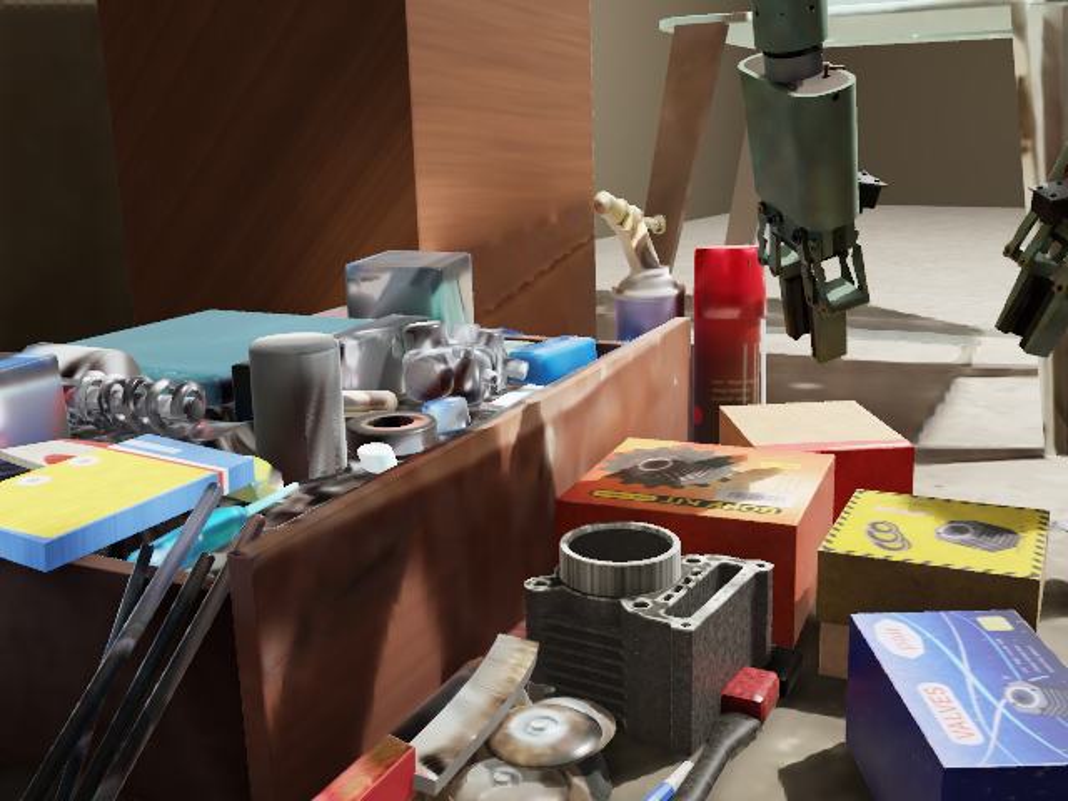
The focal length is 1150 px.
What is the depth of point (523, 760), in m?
0.553
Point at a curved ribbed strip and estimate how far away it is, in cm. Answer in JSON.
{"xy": [431, 753], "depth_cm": 52.3}
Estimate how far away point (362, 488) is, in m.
0.603
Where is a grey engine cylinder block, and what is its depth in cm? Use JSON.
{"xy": [646, 628], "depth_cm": 62.3}
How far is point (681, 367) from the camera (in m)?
1.050
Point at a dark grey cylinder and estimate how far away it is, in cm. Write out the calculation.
Position in the image: (289, 399)
Edge pixels: (248, 351), (345, 445)
Apparent size = √((345 - 248)² + (445 - 351)²) = 135 px
Physical size ≈ 8.9 cm
Depth = focal length · physical size / apparent size = 1150 · 8.9 / 135 = 75.8 cm
